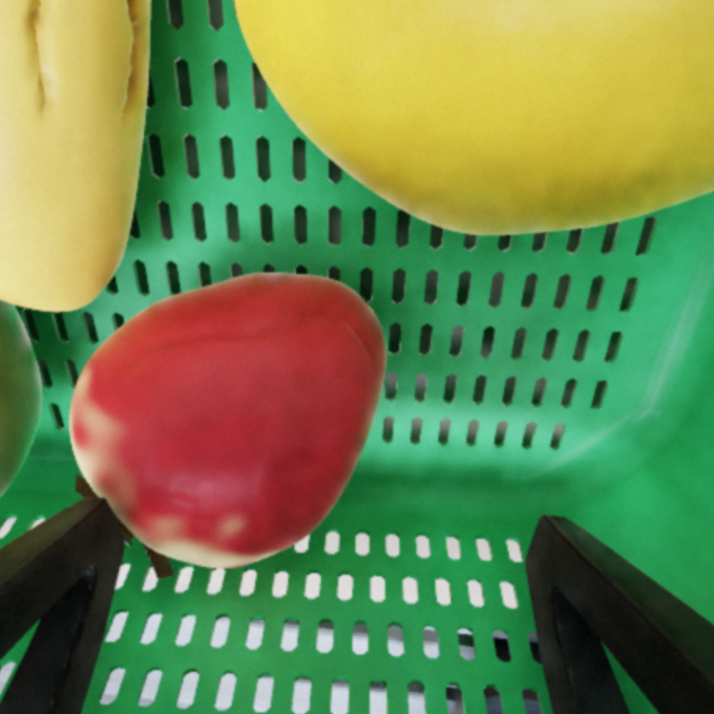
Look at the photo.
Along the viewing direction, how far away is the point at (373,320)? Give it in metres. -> 0.101 metres.
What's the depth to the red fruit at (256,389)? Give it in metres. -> 0.084 metres.
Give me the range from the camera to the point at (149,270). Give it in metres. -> 0.120 metres.
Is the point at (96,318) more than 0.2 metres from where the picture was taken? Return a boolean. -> False
